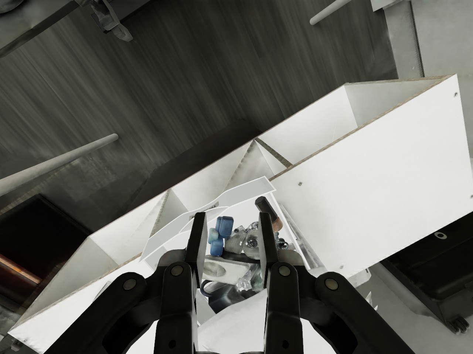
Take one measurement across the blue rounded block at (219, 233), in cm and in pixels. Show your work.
True size ≈ 4.8 cm
Opposite edges: (215, 255), (223, 216)
Apparent size = √((223 − 215)² + (255 − 216)²) = 40 px
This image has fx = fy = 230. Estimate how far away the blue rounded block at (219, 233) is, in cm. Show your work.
Distance from the camera = focal length × true size / apparent size = 230 × 4.8 / 40 = 27.6 cm
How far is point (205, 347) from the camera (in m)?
0.261
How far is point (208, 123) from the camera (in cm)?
116.6
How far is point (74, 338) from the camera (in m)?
0.077
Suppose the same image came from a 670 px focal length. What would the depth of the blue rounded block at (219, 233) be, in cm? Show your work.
Distance from the camera = focal length × true size / apparent size = 670 × 4.8 / 40 = 80.4 cm
